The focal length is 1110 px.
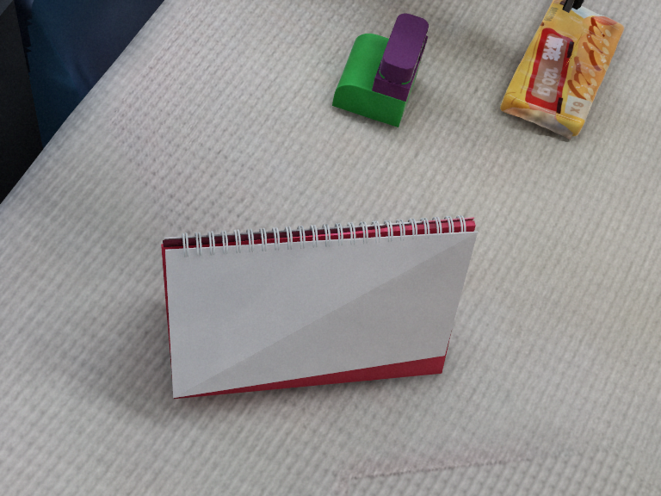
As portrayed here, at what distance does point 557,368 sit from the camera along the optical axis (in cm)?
88.8

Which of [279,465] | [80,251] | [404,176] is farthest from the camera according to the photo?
[404,176]

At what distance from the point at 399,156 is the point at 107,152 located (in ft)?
0.83

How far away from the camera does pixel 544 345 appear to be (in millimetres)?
897

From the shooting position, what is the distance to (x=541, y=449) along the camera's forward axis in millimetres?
852

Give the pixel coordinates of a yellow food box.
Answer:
[559,101]

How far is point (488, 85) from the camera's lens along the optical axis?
1025mm

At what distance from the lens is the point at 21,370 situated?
0.83 meters

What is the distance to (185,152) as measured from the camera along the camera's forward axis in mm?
947

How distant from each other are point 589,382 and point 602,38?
0.34 m

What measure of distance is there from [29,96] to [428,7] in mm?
414

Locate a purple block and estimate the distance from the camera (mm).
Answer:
(398,56), 929 mm

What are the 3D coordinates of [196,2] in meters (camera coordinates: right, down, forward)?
(-0.124, -0.228, 1.028)

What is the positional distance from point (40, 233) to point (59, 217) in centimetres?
2.1

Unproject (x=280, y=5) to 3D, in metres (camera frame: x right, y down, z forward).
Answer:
(-0.047, -0.228, 1.041)

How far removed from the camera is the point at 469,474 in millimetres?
835

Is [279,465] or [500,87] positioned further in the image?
[500,87]

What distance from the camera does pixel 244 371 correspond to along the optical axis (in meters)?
0.80
